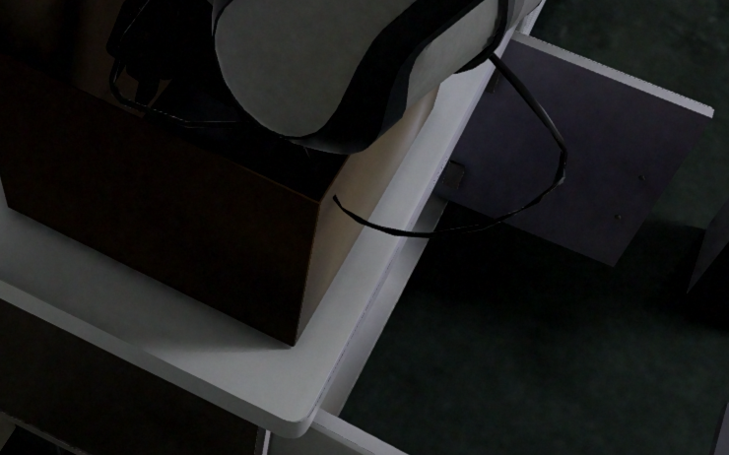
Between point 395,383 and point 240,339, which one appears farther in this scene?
point 395,383

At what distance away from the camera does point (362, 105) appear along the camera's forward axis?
16.69 inches

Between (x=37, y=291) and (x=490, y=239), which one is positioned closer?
(x=37, y=291)

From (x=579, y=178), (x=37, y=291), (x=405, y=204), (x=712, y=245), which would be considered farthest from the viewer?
(x=712, y=245)

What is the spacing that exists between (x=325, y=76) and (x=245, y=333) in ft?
1.24

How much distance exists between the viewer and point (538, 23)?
5.399ft

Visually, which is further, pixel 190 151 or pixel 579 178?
pixel 579 178

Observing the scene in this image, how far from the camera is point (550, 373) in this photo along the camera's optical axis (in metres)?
1.31

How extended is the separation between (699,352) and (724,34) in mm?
603

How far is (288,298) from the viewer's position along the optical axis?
0.70 m

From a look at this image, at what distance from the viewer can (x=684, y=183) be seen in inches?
59.39

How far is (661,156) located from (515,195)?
0.19 meters

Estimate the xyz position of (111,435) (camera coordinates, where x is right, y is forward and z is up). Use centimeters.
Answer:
(-23.0, 95.7, -19.0)

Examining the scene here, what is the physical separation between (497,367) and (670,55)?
0.65m

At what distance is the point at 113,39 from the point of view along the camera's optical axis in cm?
68.3

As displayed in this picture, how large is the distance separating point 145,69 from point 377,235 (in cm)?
23.1

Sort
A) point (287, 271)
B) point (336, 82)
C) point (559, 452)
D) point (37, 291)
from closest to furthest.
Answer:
point (336, 82) → point (287, 271) → point (37, 291) → point (559, 452)

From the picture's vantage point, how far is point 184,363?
741 millimetres

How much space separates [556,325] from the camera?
1.35 meters

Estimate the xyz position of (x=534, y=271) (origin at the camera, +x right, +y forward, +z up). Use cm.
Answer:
(22.7, 138.9, -5.9)

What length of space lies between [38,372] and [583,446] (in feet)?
2.18

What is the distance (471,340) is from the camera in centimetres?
132.0

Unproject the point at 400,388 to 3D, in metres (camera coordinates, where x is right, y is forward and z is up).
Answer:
(0.044, 1.270, -0.196)
